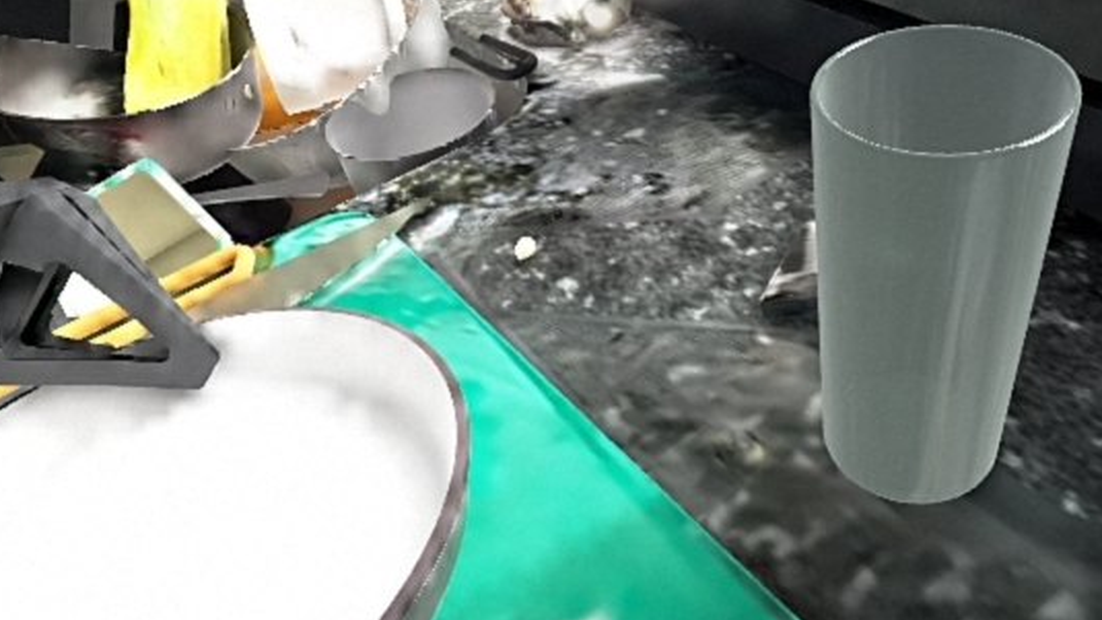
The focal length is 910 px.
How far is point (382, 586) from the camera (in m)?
0.245
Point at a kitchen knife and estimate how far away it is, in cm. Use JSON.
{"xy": [266, 287], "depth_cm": 44.1}
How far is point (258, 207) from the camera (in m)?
0.699
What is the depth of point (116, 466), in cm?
31.1
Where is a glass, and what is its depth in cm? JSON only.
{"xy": [915, 342], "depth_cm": 25.6}
